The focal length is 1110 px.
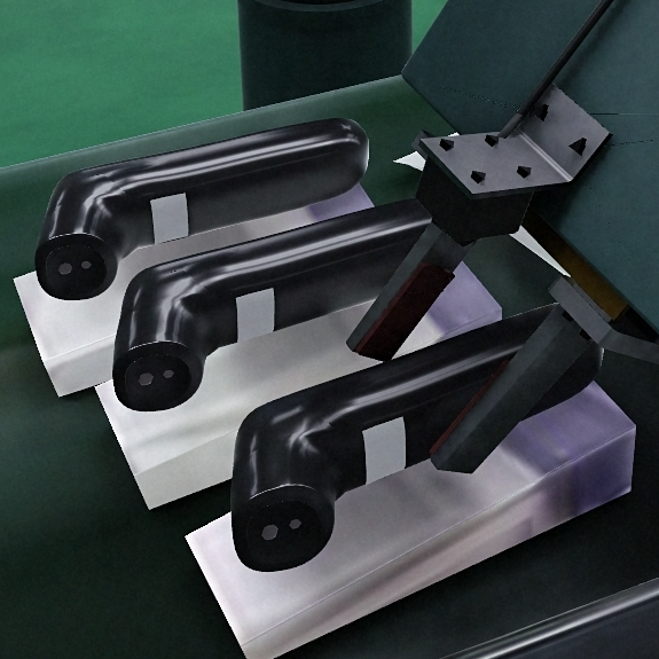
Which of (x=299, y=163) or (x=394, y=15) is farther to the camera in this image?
(x=394, y=15)

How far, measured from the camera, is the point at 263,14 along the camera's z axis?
2.980 feet

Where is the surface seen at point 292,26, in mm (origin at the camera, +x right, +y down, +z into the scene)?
(-30, -246, 905)

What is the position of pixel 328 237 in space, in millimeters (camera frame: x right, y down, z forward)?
(-1, -35, 425)

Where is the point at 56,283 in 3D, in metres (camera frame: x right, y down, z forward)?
(-0.110, -0.018, 0.446)

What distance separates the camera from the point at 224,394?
0.435m

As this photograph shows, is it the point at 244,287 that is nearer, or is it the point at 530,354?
the point at 530,354

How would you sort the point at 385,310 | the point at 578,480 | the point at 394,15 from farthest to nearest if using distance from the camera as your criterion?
the point at 394,15, the point at 578,480, the point at 385,310

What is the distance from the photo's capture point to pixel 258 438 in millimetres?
350

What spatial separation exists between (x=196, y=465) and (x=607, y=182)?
198 mm

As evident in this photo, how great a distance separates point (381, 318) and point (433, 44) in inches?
3.60

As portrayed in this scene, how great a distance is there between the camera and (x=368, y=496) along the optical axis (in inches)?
15.65

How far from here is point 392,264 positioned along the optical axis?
1.420ft

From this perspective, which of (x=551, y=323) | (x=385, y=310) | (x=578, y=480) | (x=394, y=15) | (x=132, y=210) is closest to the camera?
(x=551, y=323)

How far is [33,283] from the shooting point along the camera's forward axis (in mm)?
482

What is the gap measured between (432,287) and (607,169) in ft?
0.280

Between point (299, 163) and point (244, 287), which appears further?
point (299, 163)

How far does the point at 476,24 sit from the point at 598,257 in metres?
0.092

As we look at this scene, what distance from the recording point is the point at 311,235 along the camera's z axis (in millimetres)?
425

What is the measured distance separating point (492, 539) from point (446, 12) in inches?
7.27

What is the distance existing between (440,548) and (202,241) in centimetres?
18.1

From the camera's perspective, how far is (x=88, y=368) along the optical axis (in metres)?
0.472

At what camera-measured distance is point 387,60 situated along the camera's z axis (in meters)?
0.945
